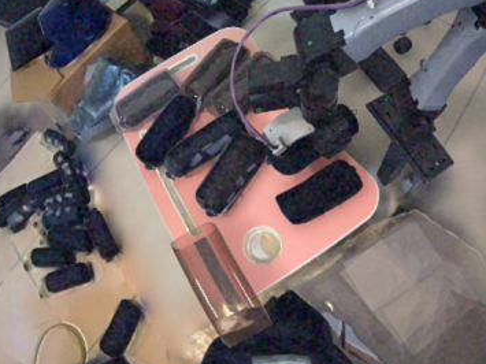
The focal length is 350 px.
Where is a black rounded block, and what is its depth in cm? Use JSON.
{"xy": [314, 199], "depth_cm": 60.2}
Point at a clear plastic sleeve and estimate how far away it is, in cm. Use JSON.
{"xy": [462, 344], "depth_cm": 62.8}
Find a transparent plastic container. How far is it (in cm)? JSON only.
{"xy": [211, 262], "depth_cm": 54.7}
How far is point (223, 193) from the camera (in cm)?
62.2
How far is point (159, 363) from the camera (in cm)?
73.7
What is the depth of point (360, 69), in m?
1.10
